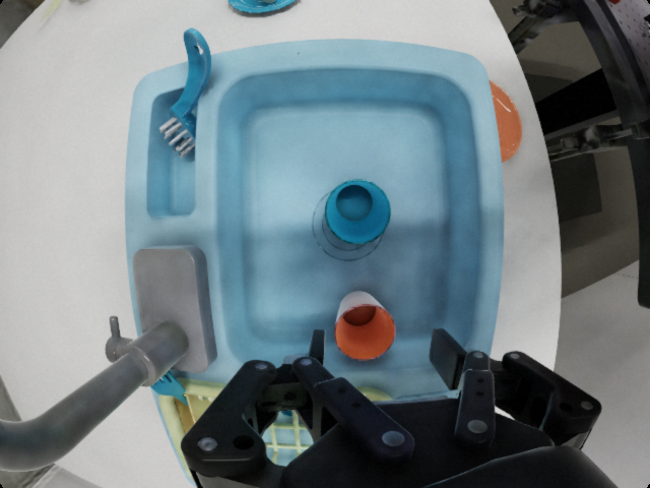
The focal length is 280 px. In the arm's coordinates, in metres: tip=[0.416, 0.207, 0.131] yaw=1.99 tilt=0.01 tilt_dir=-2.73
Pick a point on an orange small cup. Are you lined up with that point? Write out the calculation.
Orange small cup: pixel (356, 311)
Going straight down, the gripper lands at: (366, 309)
Offset right in the image ≈ -0.007 m
Offset up in the image ≈ -0.001 m
Image right, in the arm's axes = (cos(yaw), sin(yaw)) = (cos(1.99), sin(1.99)) = (-0.407, 0.913)
Image up, in the arm's axes = (-sin(yaw), cos(yaw)) = (-0.913, -0.407)
Move = offset right × image right + offset up × image up = -0.007 × (-0.407, 0.913) + (-0.001) × (-0.913, -0.407) = (0.004, -0.006) m
Target = tip + move = (0.416, 0.207) + (0.004, -0.006) = (0.420, 0.201) m
Distance to move = √(0.004² + (-0.006)²) = 0.007 m
Lined up (within 0.02 m)? 0.007 < 0.02, so yes
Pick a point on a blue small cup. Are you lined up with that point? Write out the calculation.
Blue small cup: pixel (358, 210)
Going straight down, the gripper lands at: (366, 309)
Offset right in the image ≈ -0.009 m
Offset up in the image ≈ 0.080 m
Image right, in the arm's axes = (cos(yaw), sin(yaw)) = (cos(1.99), sin(1.99)) = (-0.407, 0.913)
Image up, in the arm's axes = (-sin(yaw), cos(yaw)) = (-0.913, -0.407)
Move = offset right × image right + offset up × image up = -0.009 × (-0.407, 0.913) + 0.080 × (-0.913, -0.407) = (-0.069, -0.041) m
Target = tip + move = (0.416, 0.207) + (-0.069, -0.041) = (0.347, 0.166) m
Distance to move = √((-0.069)² + (-0.041)²) = 0.080 m
Lined up (within 0.02 m)? 0.080 ≥ 0.02, so no
